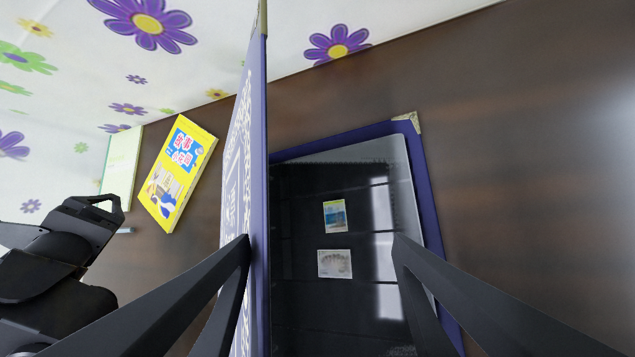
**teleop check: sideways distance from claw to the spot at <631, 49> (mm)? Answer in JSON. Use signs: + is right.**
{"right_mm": 285}

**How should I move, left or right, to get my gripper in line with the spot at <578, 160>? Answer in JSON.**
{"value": "right"}

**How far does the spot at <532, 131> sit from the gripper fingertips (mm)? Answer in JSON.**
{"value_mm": 255}

